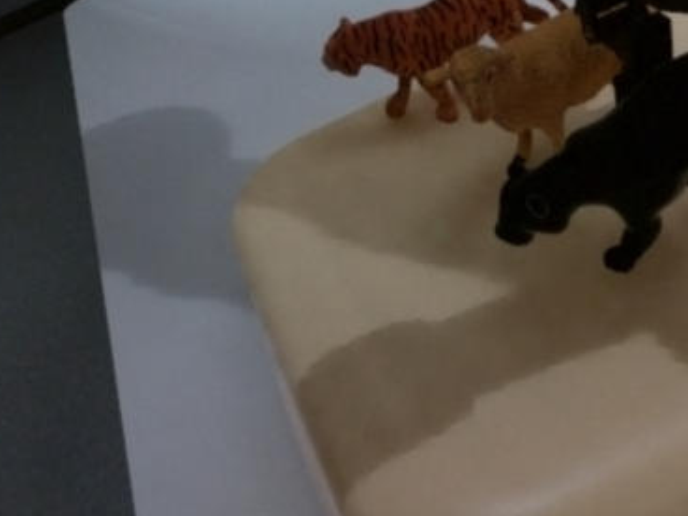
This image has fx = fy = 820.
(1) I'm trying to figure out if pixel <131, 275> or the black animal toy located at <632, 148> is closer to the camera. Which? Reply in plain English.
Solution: That's the black animal toy located at <632, 148>.
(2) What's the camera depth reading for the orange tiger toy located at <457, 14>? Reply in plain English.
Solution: That's 31.9 cm.
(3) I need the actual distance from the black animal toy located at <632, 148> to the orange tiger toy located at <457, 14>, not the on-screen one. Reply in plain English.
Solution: The distance is about 12.1 cm.
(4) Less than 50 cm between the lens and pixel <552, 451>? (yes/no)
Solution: Yes.
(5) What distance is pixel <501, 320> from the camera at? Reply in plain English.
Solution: It's about 26.1 cm away.
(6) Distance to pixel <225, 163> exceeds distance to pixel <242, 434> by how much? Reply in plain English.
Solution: About 16.5 cm further away.
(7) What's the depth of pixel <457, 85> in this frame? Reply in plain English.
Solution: Its depth is about 26.1 cm.
